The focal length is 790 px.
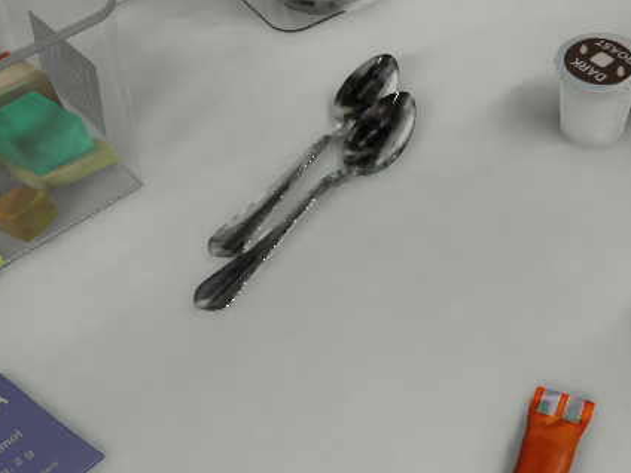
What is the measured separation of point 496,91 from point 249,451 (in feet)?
0.871

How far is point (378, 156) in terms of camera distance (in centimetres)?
45.3

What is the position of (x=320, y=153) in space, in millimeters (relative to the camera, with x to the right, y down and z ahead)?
(5, -47, 465)

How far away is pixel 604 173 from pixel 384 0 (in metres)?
0.215

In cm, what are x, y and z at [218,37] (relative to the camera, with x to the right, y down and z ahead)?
(-6.0, -13.0, 55.3)

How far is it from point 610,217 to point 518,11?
0.192m

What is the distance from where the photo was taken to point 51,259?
44.1cm

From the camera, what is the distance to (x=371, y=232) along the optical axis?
42.0 centimetres

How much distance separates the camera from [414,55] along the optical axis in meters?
0.514

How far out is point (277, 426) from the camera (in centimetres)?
35.2

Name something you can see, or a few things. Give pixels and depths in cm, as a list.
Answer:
- blue sachet (2, 458): 36.2 cm
- coffee pod (618, 69): 40.9 cm
- metal spoons (380, 137): 45.9 cm

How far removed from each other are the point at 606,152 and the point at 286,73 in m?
0.207

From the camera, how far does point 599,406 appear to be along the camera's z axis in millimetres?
331

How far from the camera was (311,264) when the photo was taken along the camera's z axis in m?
0.412

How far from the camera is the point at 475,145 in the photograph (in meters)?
0.452
